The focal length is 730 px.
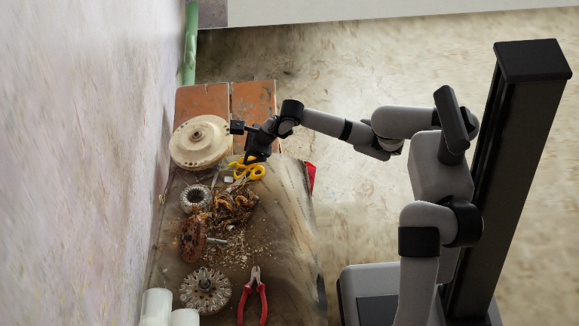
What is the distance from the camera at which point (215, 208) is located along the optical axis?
7.017 ft

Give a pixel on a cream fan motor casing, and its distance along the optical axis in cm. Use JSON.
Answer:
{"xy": [203, 142], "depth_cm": 222.4}

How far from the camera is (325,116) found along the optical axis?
2039mm

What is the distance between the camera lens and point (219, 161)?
7.447 feet

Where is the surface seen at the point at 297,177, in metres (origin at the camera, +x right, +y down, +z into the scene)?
(0.025, 0.046, 2.268)

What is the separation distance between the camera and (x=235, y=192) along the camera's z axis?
7.147 feet

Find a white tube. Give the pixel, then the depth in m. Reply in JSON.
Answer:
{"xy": [151, 312], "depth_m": 1.834}

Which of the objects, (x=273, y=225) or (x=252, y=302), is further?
(x=273, y=225)

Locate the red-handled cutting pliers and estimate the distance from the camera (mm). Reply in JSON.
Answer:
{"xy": [261, 289], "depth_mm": 1927}

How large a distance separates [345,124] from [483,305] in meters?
0.637

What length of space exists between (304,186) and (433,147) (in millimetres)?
680

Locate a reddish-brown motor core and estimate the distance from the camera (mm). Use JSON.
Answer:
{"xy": [188, 244], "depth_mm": 2009}

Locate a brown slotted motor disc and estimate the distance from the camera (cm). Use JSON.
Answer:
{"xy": [203, 280], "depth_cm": 186.9}

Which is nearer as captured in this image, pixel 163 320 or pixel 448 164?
pixel 448 164

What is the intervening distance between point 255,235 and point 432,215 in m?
0.706

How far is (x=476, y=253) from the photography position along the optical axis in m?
1.847

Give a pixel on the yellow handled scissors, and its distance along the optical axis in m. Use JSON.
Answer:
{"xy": [237, 182], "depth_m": 2.203}

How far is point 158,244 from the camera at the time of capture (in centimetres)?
207.0

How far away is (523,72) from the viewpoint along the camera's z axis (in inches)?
55.18

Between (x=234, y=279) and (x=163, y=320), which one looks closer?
(x=163, y=320)

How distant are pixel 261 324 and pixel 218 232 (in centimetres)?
33.7

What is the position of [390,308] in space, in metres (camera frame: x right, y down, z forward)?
(0.309, 0.442, 2.228)

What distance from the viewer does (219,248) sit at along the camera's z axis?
6.754ft
